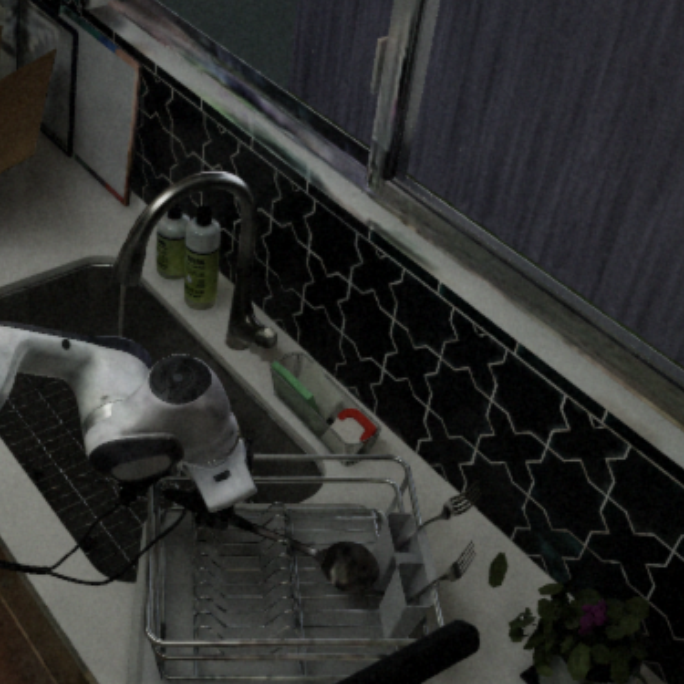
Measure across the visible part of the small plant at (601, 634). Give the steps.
Real span ≈ 17.3 cm
Edge pixels: (538, 673), (649, 606)
Span in pixels = sqrt((649 - 538)^2 + (673 - 606)^2) = 130 px
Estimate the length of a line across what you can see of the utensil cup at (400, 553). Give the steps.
Real span ≈ 16.4 cm
Edge pixels: (392, 512), (415, 627)
Span in pixels = sqrt((415 - 392)^2 + (627 - 512)^2) = 117 px
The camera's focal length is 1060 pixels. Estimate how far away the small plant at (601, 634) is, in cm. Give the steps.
Depth = focal length * real span / span in pixels = 1060 * 17.3 / 130 = 141.1 cm
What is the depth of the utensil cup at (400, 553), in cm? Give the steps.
Depth = focal length * real span / span in pixels = 1060 * 16.4 / 117 = 148.6 cm
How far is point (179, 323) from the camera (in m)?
1.97
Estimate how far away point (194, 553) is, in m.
1.51
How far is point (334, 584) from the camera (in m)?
1.48
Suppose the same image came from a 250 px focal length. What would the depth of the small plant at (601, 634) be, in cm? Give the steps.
Depth = focal length * real span / span in pixels = 250 * 17.3 / 130 = 33.3 cm
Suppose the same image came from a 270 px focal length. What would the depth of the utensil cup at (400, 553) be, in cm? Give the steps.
Depth = focal length * real span / span in pixels = 270 * 16.4 / 117 = 37.8 cm
